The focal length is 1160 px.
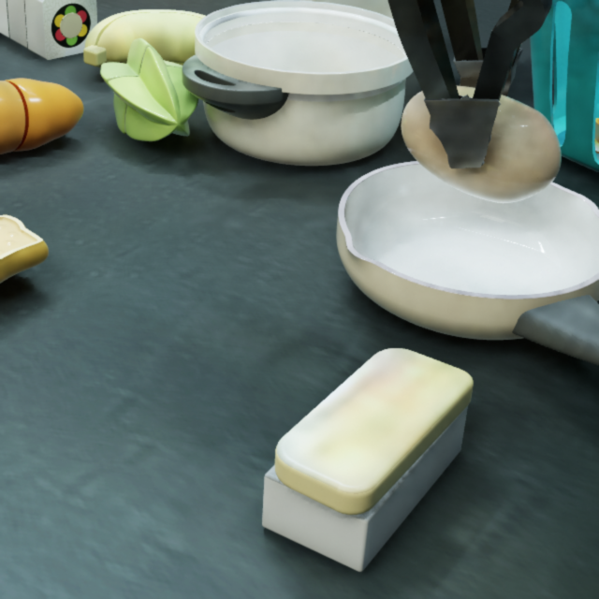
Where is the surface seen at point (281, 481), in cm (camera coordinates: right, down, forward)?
(-0.5, 5.5, 34.7)

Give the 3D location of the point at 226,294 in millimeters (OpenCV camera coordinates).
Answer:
(-30, -2, 485)

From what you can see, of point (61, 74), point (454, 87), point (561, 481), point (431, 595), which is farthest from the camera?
point (61, 74)

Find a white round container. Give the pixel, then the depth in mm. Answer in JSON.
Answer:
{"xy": [314, 106], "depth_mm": 570}

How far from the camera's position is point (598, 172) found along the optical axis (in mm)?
612

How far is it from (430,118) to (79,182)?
0.207 meters

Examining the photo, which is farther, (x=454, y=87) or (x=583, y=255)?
(x=583, y=255)

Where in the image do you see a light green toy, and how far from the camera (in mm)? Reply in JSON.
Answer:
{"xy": [172, 101], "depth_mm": 577}

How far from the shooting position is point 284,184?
57.9 centimetres

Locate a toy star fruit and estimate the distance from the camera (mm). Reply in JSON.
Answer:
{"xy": [115, 67], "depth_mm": 615}

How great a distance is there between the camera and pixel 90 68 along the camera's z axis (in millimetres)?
702

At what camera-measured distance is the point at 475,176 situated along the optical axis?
45.1 cm

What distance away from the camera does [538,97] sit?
615 mm

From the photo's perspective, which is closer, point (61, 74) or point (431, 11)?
point (431, 11)

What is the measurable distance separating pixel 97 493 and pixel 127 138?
0.937 ft

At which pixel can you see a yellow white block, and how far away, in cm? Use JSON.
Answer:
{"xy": [385, 414], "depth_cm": 36.4}

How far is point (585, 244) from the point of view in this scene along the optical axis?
50.2 centimetres

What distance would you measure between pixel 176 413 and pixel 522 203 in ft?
0.668

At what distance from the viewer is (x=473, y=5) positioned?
47.9 cm

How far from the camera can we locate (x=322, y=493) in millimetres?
338

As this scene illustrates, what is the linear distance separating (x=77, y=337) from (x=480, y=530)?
176 millimetres
